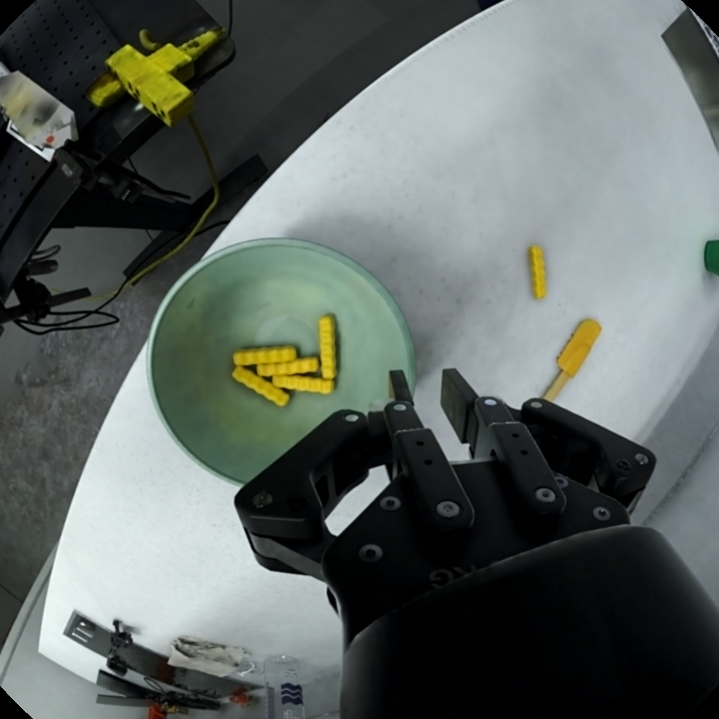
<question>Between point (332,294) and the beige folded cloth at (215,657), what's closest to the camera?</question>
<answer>point (332,294)</answer>
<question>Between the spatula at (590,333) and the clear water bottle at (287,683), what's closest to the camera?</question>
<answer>spatula</answer>
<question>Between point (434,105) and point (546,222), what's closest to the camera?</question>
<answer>point (434,105)</answer>
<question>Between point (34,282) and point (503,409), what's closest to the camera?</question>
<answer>point (503,409)</answer>
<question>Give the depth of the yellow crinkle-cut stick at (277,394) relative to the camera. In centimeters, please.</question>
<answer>26.1</answer>
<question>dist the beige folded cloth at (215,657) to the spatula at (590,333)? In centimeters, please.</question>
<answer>82.7</answer>
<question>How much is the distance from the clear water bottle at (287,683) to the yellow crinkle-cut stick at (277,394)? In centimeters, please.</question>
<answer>58.3</answer>
